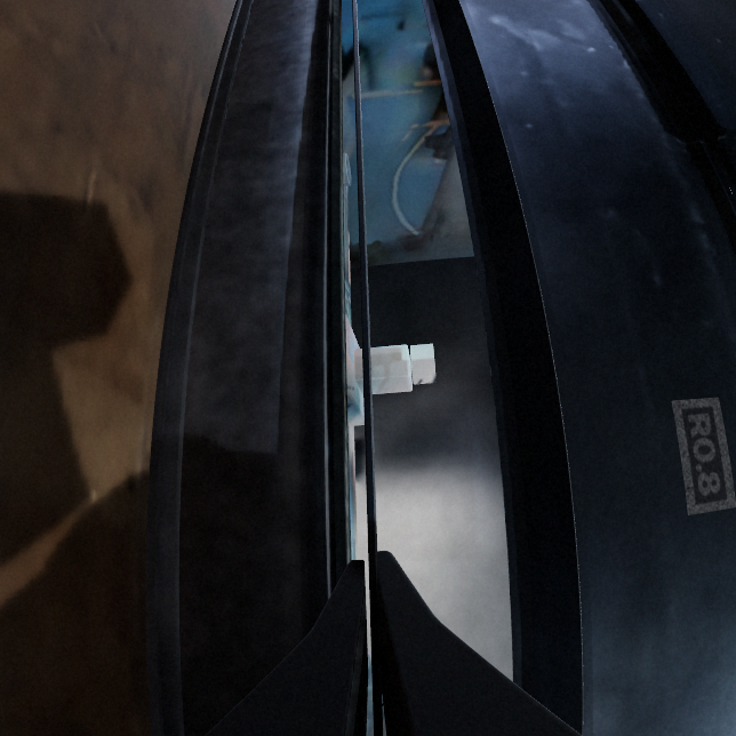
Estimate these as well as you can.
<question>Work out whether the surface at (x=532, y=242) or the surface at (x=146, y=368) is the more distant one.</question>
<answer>The surface at (x=532, y=242).</answer>
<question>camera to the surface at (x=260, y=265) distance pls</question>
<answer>About 16.2 centimetres.</answer>
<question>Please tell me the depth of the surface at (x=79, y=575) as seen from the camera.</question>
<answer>About 9.3 centimetres.</answer>
